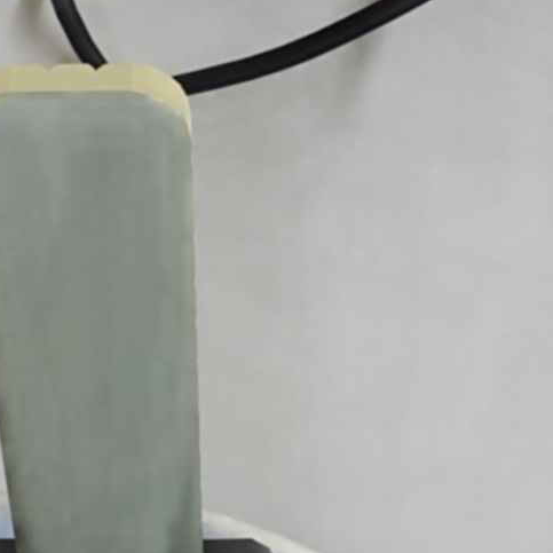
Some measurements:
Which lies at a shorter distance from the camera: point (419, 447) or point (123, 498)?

point (123, 498)

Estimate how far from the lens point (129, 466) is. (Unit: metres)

0.062 meters

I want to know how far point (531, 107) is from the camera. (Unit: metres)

0.238 meters

